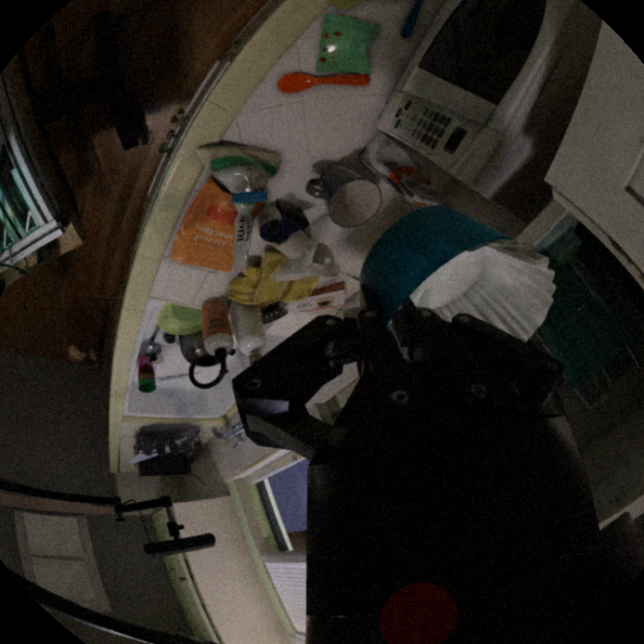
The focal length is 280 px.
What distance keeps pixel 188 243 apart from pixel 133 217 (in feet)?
3.56

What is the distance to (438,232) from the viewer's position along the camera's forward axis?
0.13 meters

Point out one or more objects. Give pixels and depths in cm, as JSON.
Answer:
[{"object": "white soap pump bottle", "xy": [251, 329], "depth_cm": 59.6}, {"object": "orange spoon", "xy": [298, 81], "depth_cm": 31.5}, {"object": "grey mug", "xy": [349, 207], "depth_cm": 49.3}, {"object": "yellow rubber gloves", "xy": [257, 295], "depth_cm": 59.9}, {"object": "blue container", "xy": [388, 260], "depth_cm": 14.5}]

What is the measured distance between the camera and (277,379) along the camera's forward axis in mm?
89

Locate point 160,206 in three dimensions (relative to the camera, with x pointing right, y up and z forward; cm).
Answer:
(-27.5, 19.4, 39.1)

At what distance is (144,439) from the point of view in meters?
1.11

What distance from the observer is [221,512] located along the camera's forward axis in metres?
1.07

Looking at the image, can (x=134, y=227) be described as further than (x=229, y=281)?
Yes

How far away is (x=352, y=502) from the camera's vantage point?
48 millimetres

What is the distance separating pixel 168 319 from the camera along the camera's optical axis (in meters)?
0.80

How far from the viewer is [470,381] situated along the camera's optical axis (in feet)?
0.25

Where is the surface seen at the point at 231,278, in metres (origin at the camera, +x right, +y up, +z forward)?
(-0.203, 0.096, 0.599)

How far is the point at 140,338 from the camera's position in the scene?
2.141 ft

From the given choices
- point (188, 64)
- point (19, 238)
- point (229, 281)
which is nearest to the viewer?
point (19, 238)

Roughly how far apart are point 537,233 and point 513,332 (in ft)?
0.46

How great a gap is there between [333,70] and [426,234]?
0.39 m

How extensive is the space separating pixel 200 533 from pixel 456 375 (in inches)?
55.54

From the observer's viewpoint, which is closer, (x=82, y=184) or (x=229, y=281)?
(x=229, y=281)
